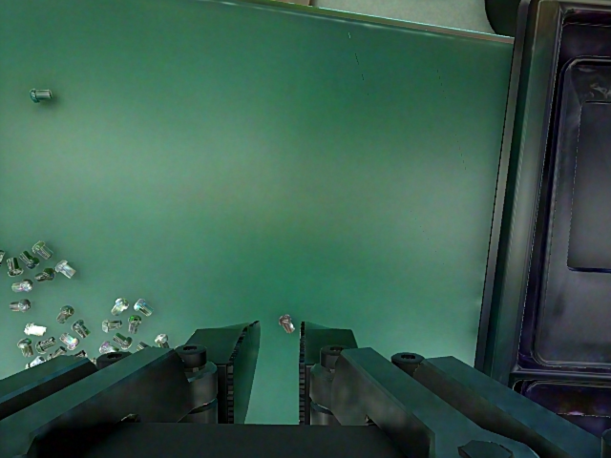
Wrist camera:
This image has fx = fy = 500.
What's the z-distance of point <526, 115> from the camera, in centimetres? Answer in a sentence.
Point <526, 115> sits 17.3 cm from the camera.

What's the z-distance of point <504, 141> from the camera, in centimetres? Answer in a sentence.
Point <504, 141> sits 17.9 cm from the camera.

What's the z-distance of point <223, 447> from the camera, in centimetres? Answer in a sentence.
Point <223, 447> sits 6.3 cm from the camera.

